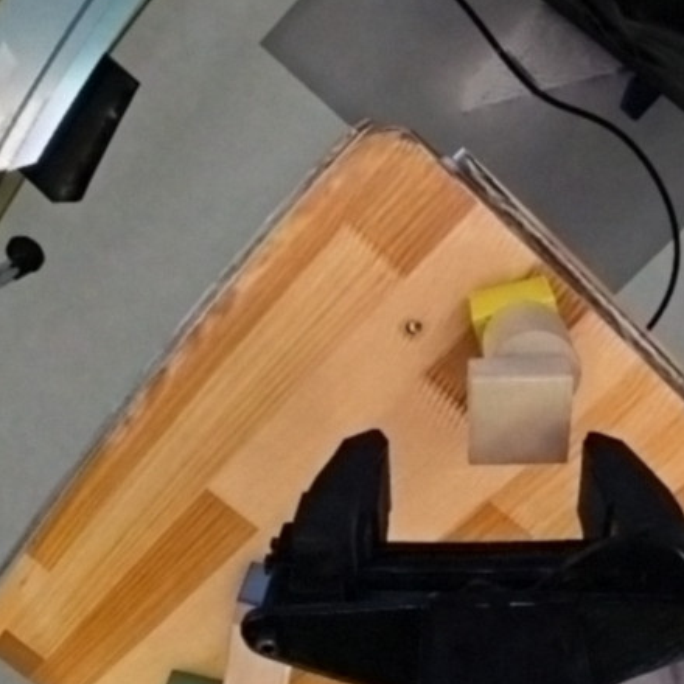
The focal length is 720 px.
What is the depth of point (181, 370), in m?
0.280
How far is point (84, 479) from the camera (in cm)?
29.8
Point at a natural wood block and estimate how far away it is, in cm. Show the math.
Location: (537, 404)
Edge pixels: (520, 357), (520, 464)
Span in the image = 464 - 357 = 107 px
Physical span ≈ 3.2 cm
Depth = focal length × physical span / span in the image = 720 × 3.2 / 107 = 21.5 cm
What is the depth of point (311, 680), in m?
0.333
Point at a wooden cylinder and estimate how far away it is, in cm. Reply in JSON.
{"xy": [544, 331], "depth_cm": 21.0}
